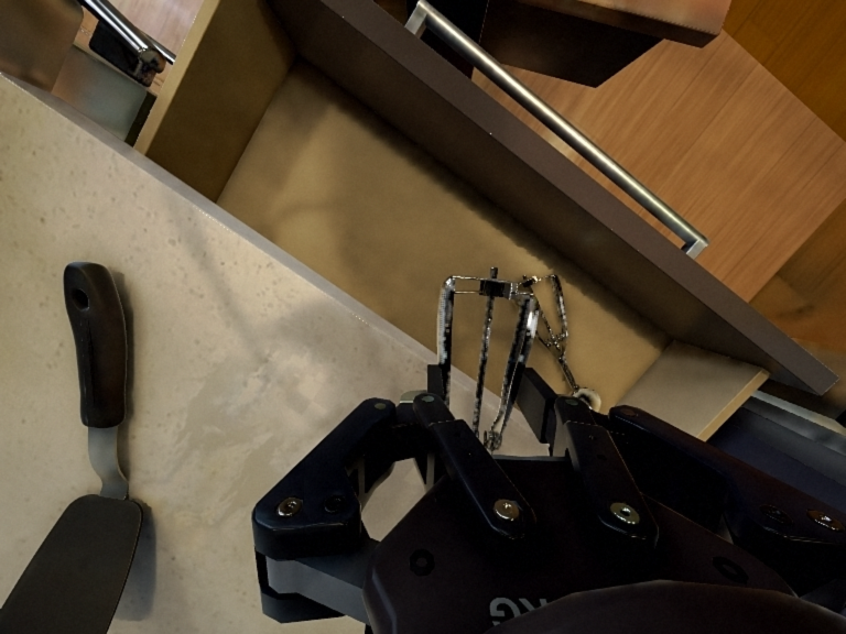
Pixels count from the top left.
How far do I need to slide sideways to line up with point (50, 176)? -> About 11.2 inches to the left.
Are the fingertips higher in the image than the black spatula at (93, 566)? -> Yes.
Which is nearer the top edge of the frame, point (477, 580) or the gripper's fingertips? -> The gripper's fingertips are closer to the top edge than point (477, 580).
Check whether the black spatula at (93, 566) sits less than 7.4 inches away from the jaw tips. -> No.
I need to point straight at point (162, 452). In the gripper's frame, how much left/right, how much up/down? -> The in-plane displacement from the gripper axis to point (162, 452) amounts to 9.5 inches to the left and 3.5 inches down.
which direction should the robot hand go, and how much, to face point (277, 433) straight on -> Translate 5.7 inches to the left and 2.8 inches down.
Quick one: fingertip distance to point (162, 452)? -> It's 10.3 inches.
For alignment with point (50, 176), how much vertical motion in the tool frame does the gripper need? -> Roughly 4.7 inches up.
